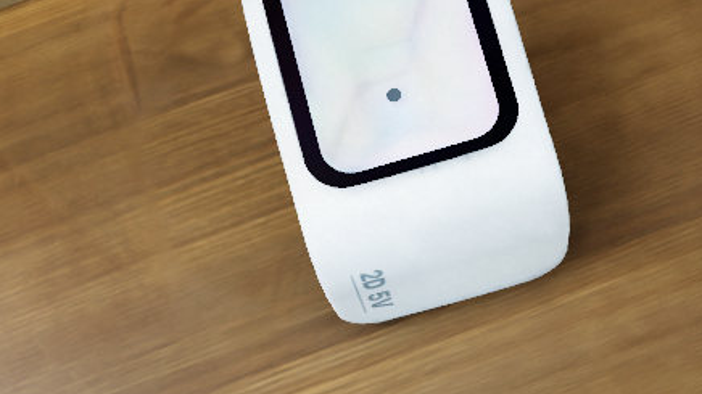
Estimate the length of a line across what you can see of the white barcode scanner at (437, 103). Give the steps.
True size ≈ 8.7 cm
Edges: (278, 148), (532, 77)
Apparent size = sqrt((532 - 278)^2 + (148 - 77)^2) = 264 px
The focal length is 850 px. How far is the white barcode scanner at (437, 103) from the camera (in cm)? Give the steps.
Distance = focal length * true size / apparent size = 850 * 8.7 / 264 = 28.0 cm
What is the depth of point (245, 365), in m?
0.327
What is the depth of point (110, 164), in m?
0.377
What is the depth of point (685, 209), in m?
0.330
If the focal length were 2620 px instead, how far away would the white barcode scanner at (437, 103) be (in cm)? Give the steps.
Distance = focal length * true size / apparent size = 2620 * 8.7 / 264 = 86.3 cm
